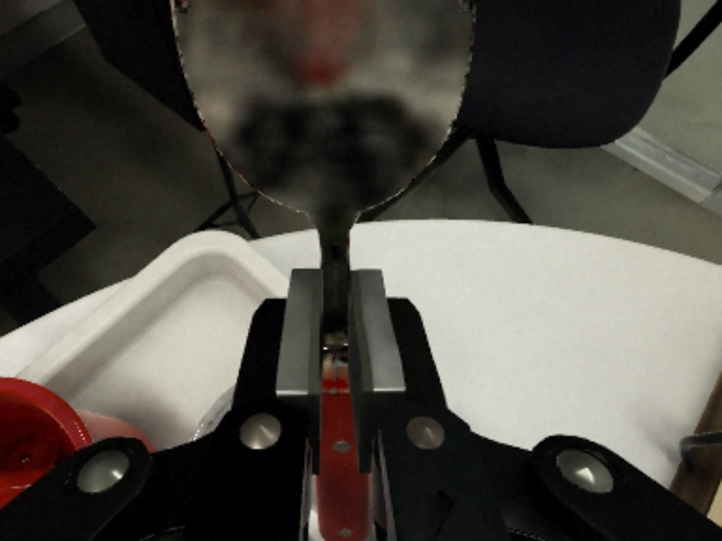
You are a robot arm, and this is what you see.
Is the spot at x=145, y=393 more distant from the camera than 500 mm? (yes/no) no
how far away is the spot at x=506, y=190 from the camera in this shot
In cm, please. 103.4 cm
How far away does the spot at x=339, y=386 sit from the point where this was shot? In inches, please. 4.1 in
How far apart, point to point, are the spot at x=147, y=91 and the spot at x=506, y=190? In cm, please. 104.1 cm
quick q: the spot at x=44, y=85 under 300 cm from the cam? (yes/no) yes
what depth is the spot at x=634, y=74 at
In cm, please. 69.7 cm
